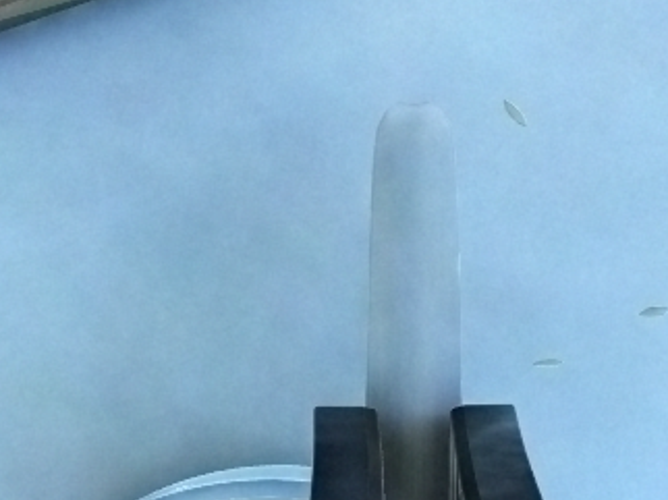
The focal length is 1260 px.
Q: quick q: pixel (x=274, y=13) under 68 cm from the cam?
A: Yes.
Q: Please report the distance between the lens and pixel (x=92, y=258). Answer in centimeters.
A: Around 30.0 cm.
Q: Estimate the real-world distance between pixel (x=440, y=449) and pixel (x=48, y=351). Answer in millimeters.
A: Around 183 mm.
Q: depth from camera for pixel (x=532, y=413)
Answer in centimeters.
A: Around 29.5 cm.
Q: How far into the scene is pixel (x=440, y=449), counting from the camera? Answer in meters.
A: Around 0.132 m.
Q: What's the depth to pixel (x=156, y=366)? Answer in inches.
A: Around 11.7 in.
